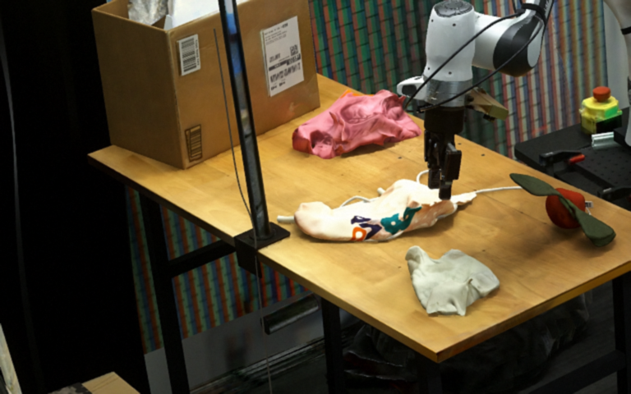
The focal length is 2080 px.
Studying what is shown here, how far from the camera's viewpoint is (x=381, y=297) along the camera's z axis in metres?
3.78

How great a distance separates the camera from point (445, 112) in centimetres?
372.2

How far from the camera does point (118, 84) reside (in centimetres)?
442.3

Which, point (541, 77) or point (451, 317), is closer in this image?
point (451, 317)

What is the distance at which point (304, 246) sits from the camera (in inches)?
157.18

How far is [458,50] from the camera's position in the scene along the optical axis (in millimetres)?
3641

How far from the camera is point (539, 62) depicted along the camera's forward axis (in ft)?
17.92

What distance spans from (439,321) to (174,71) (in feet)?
3.01

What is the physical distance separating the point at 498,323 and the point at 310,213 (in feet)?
1.76

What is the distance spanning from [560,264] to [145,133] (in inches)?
41.00

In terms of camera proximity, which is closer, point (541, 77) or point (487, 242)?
point (487, 242)

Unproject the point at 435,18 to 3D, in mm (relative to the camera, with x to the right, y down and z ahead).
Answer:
(212, -317, 3685)

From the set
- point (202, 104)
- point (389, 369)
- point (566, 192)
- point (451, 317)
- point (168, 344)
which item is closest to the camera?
point (451, 317)

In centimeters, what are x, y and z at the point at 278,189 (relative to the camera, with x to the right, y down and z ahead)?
(-7.4, -1.6, 423.5)

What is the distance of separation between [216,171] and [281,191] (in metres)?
0.19

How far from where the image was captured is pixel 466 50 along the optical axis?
3.69m

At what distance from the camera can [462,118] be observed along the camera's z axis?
12.283ft

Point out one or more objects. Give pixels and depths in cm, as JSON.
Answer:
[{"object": "stop button", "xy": [605, 109], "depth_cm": 451.9}, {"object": "crumpled pink cloth", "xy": [383, 112], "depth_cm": 434.6}, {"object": "red plush toy", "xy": [563, 211], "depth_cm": 390.5}, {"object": "white cloth", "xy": [433, 290], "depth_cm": 370.7}]
